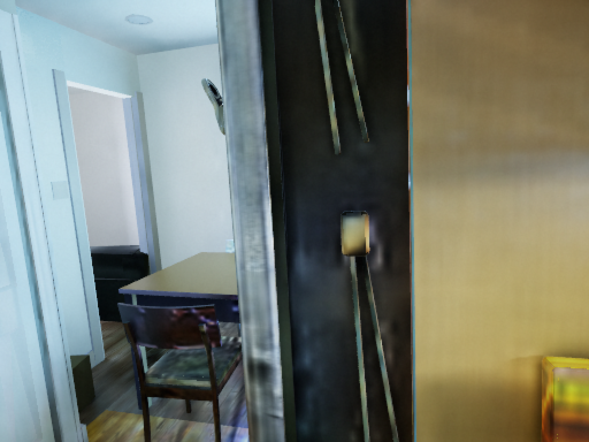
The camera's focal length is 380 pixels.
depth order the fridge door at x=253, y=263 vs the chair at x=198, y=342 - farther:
chair
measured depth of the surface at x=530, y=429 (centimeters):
30.7
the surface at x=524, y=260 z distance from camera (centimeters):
28.8
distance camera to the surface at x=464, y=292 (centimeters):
30.3
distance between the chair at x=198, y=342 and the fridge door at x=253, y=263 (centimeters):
138.2
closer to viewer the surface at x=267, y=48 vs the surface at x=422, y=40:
surface at x=422, y=40
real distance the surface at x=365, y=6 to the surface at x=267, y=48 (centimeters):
9.0
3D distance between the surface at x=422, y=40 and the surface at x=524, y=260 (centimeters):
18.4
